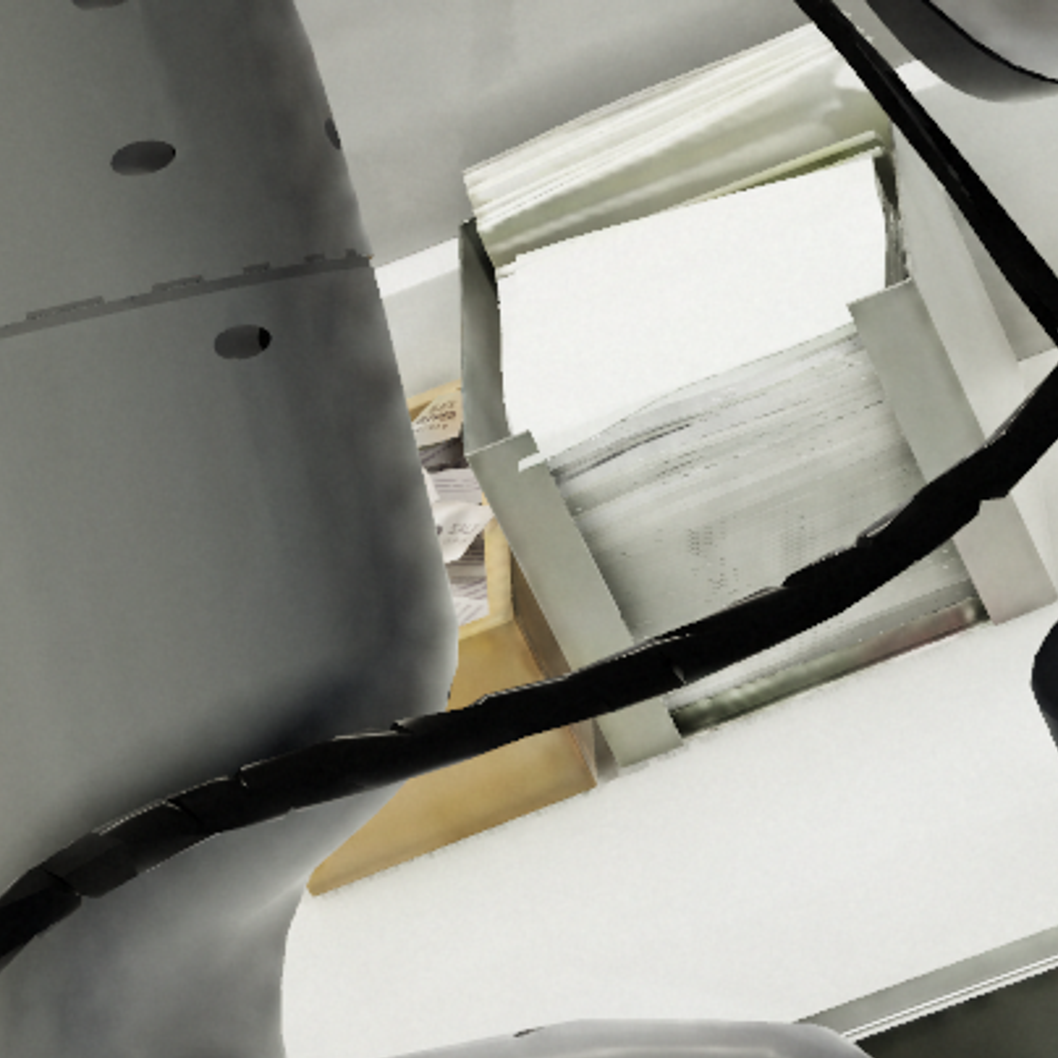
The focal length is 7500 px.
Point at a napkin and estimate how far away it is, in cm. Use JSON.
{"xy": [729, 289], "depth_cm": 216.7}
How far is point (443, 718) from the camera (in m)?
1.313
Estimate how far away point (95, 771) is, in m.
1.299
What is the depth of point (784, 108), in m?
2.233
